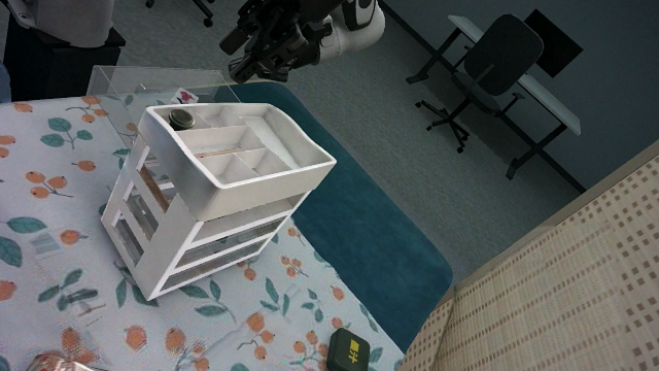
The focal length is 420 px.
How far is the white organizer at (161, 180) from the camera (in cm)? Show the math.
Physical size: about 32.8 cm
Edge pixels: (166, 68), (247, 258)
Size in the image = sqrt((247 - 166)^2 + (258 - 68)^2) = 207 px
Depth = focal length * physical size / size in the image = 420 * 32.8 / 207 = 66.6 cm
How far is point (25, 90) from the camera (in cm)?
87.1
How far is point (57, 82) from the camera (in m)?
0.84
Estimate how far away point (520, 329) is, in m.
0.85
